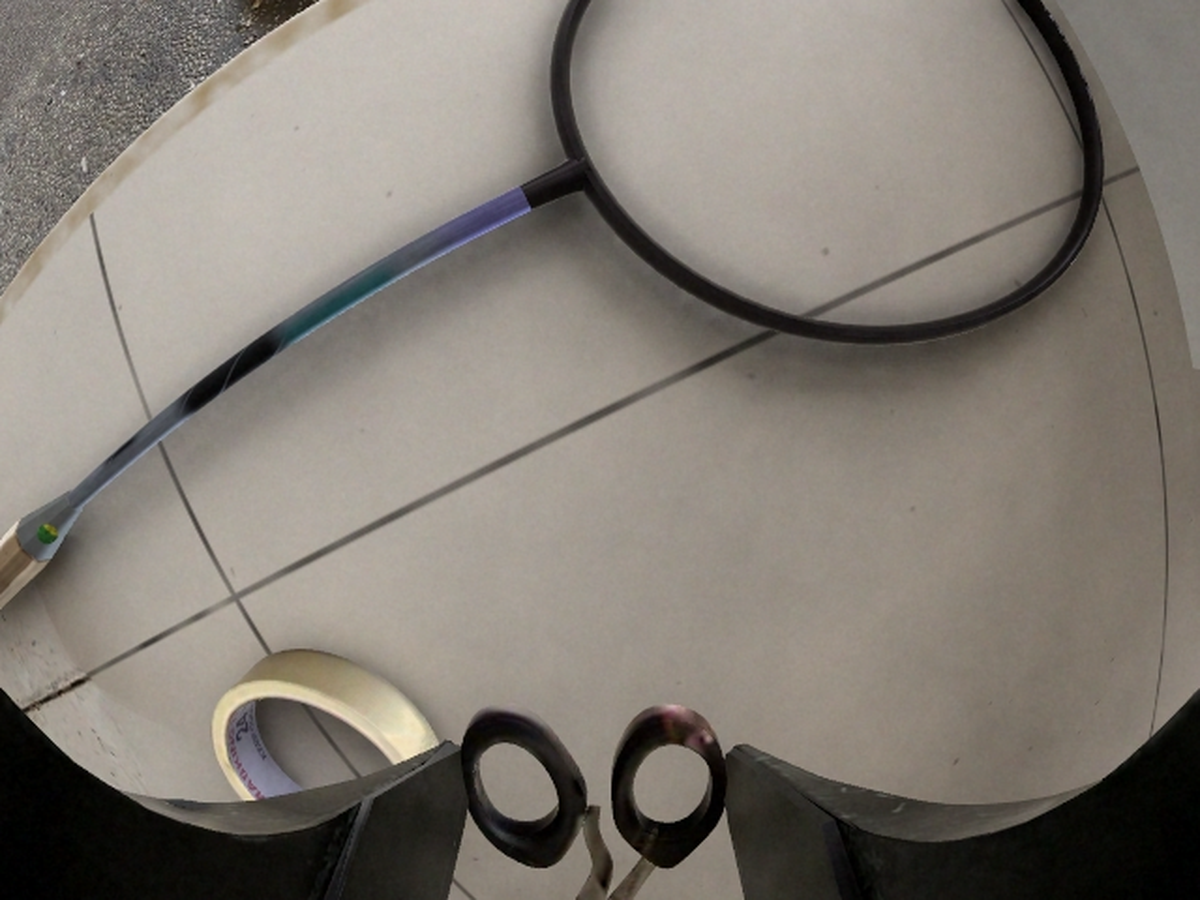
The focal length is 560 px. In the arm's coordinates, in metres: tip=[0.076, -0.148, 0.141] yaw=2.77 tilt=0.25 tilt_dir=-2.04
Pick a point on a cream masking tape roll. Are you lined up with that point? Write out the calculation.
Cream masking tape roll: pixel (244, 769)
Going straight down, the gripper lands at: (590, 614)
Error right in the picture ~ -0.140 m
Error up in the picture ~ -0.072 m
Picture right, in the arm's axes = (cos(yaw), sin(yaw)) = (cos(2.77), sin(2.77)) = (-0.932, 0.363)
Picture up, in the arm's axes = (-sin(yaw), cos(yaw)) = (-0.363, -0.932)
Move = error right * picture right + error up * picture up = -0.140 * (-0.932, 0.363) + (-0.072) * (-0.363, -0.932) = (0.157, 0.016) m
New position = tip + move = (0.076, -0.148) + (0.157, 0.016) = (0.233, -0.132) m
Distance to move = sqrt(0.157**2 + 0.016**2) = 0.158 m
Lined up (within 0.02 m)? 0.158 >= 0.02, so no
